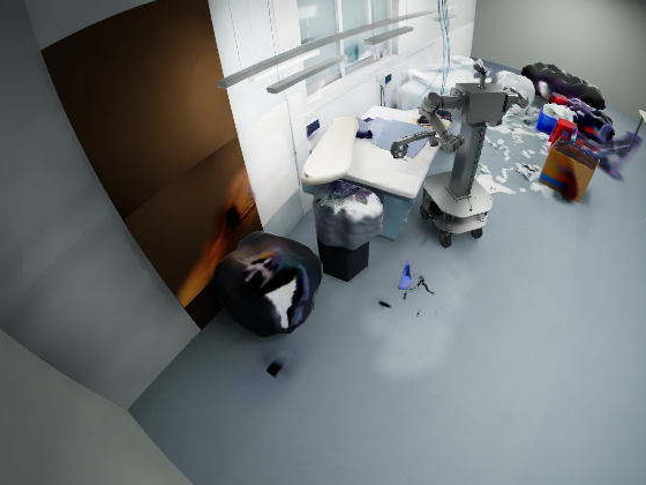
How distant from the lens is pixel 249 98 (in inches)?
70.86

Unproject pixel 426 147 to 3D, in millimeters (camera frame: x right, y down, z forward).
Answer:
(787, -726, 2306)

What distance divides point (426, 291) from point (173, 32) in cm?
230.0

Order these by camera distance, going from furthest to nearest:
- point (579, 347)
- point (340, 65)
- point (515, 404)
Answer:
1. point (340, 65)
2. point (579, 347)
3. point (515, 404)

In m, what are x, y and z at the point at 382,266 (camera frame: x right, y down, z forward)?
(0.469, 0.187, 2.519)

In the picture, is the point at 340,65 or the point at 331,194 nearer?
the point at 331,194

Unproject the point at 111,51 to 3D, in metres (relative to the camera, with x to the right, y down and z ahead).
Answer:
(-0.881, -0.791, 0.974)

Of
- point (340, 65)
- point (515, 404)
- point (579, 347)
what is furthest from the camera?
point (340, 65)

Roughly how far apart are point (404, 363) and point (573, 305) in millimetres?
1555

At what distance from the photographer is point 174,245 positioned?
68.15 inches

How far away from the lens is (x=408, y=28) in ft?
5.652

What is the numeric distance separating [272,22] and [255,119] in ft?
2.143

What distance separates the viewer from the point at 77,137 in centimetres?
102.9

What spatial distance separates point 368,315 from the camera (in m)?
2.233

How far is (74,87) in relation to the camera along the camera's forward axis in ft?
3.002

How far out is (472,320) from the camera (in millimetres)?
2118

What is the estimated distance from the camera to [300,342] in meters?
2.133

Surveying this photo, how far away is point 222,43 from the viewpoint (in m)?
1.431

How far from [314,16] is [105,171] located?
207.8 centimetres

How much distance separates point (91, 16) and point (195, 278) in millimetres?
1611

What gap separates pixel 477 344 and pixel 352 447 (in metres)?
1.083

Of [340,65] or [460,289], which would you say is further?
[340,65]
